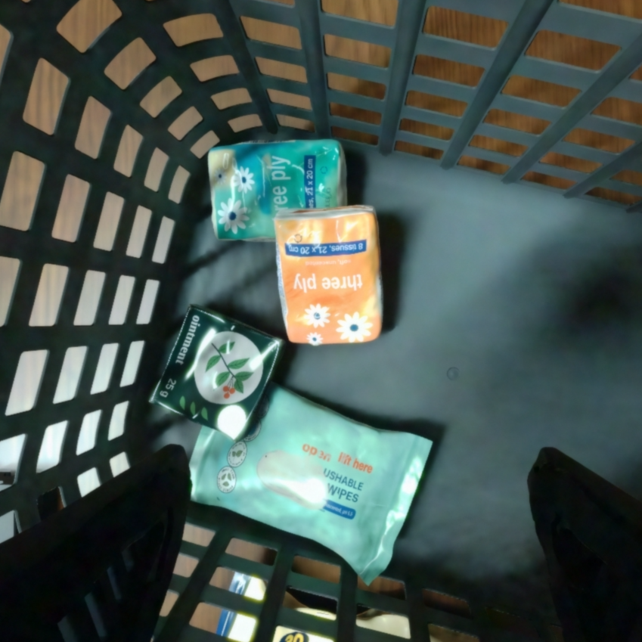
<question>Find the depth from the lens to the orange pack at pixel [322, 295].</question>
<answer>22.1 cm</answer>
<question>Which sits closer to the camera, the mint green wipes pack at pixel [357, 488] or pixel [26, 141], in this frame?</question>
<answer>Pixel [26, 141]</answer>
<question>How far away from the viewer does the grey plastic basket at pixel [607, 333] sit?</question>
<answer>24.3 cm</answer>
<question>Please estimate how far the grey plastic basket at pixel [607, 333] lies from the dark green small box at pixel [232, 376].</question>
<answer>22.3 cm</answer>
